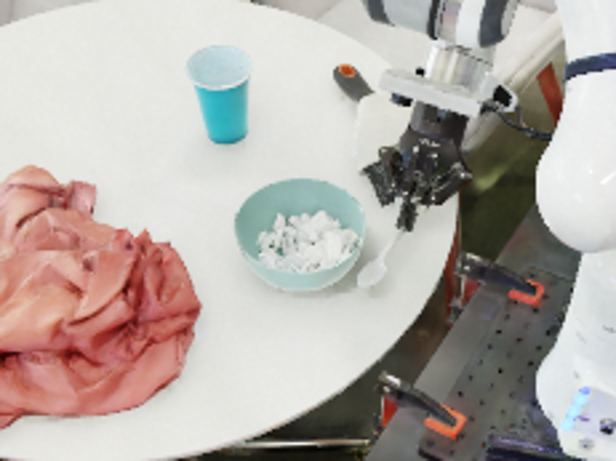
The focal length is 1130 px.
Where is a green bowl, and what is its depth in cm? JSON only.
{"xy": [310, 190], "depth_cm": 151.1}
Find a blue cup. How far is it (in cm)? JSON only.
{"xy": [222, 118], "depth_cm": 159.5}
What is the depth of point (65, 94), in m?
1.717
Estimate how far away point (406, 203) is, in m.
1.467
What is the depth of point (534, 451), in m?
1.174
